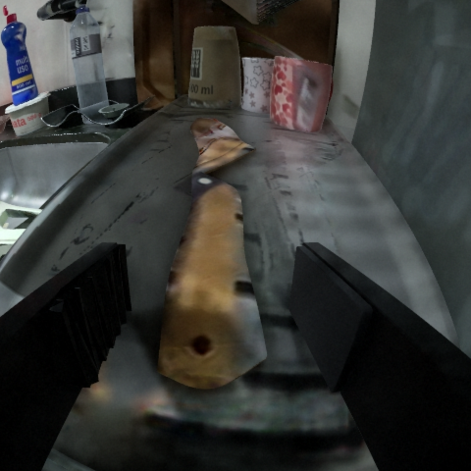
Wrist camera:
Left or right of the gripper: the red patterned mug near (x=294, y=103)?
right
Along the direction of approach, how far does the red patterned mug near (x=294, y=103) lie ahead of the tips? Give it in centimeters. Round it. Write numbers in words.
twenty centimetres
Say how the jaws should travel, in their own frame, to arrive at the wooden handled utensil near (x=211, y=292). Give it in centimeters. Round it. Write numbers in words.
right: zero centimetres; down: one centimetre; forward: one centimetre
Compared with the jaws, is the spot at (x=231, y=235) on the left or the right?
right
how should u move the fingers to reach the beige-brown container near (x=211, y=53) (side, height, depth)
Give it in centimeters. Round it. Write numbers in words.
right: zero centimetres; up: twenty-one centimetres; forward: twenty-six centimetres
